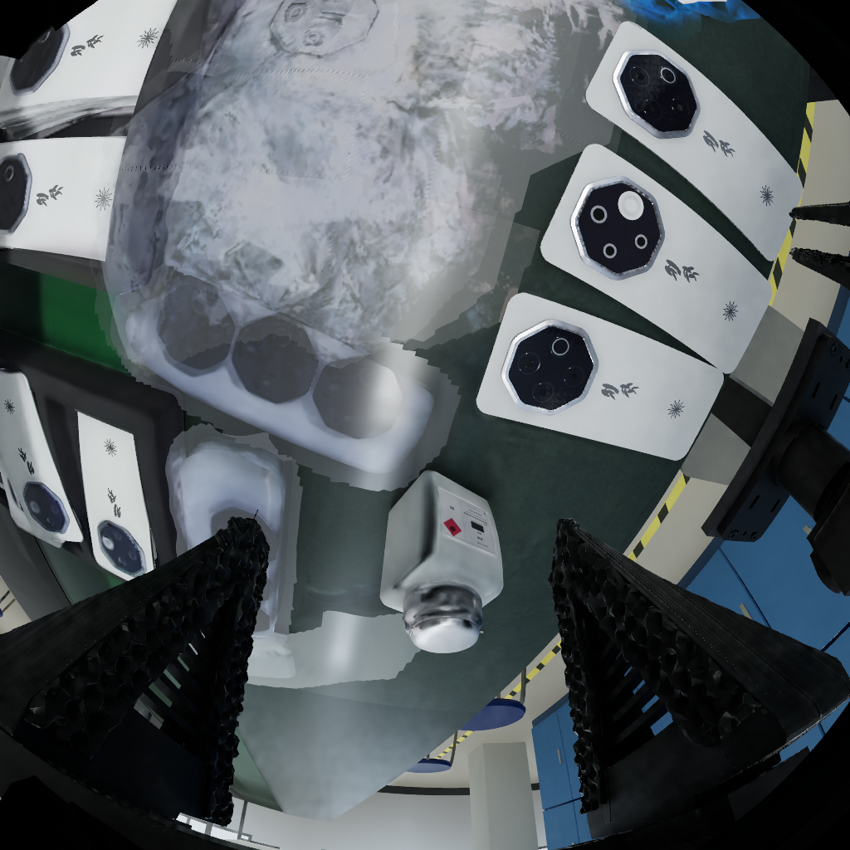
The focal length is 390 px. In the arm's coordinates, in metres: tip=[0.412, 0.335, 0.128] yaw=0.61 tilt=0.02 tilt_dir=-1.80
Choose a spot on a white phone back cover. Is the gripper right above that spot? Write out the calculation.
White phone back cover: pixel (677, 283)
Where the gripper would land: (416, 365)
Error right in the image: about 0.154 m
Error up in the image: about 0.060 m
Image right, in the arm's axes = (cos(yaw), sin(yaw)) = (cos(0.61), sin(0.61)) = (0.820, 0.573)
Image up, in the arm's axes = (-sin(yaw), cos(yaw)) = (-0.573, 0.820)
Move = error right * image right + error up * image up = 0.154 * (0.820, 0.573) + 0.060 * (-0.573, 0.820) = (0.092, 0.137) m
Target = tip + move = (0.412, 0.335) + (0.092, 0.137) = (0.504, 0.472) m
Distance to move = sqrt(0.092^2 + 0.137^2) = 0.165 m
Lined up (within 0.02 m)? 0.165 >= 0.02, so no
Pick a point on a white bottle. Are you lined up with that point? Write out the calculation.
White bottle: pixel (437, 506)
Where the gripper would land: (416, 365)
Error right in the image: about 0.012 m
Error up in the image: about -0.068 m
Image right, in the arm's axes = (cos(yaw), sin(yaw)) = (cos(0.61), sin(0.61)) = (0.820, 0.573)
Image up, in the arm's axes = (-sin(yaw), cos(yaw)) = (-0.573, 0.820)
Move = error right * image right + error up * image up = 0.012 * (0.820, 0.573) + (-0.068) * (-0.573, 0.820) = (0.049, -0.049) m
Target = tip + move = (0.412, 0.335) + (0.049, -0.049) = (0.461, 0.286) m
Distance to move = sqrt(0.049^2 + (-0.049)^2) = 0.069 m
Lined up (within 0.02 m)? 0.069 >= 0.02, so no
